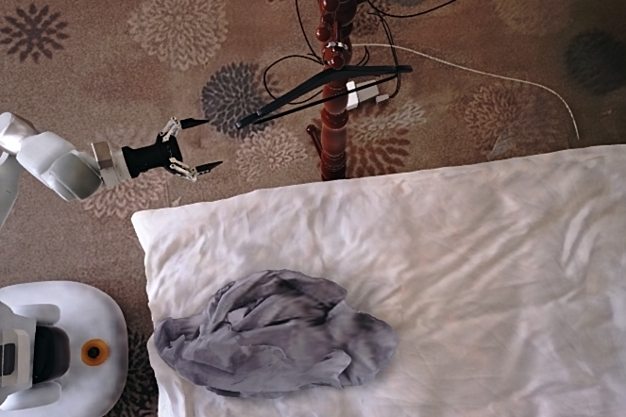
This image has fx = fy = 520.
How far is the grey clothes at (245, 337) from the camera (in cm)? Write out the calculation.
Actual span: about 68.3 cm
Opposite edges: (155, 349), (382, 320)
Apparent span = sqrt((382 - 155)^2 + (349 - 320)^2) = 229 px
Depth = focal length * actual span / apparent span = 520 * 68.3 / 229 = 155.1 cm
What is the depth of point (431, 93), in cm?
249.3
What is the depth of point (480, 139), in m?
2.474
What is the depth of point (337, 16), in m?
1.015
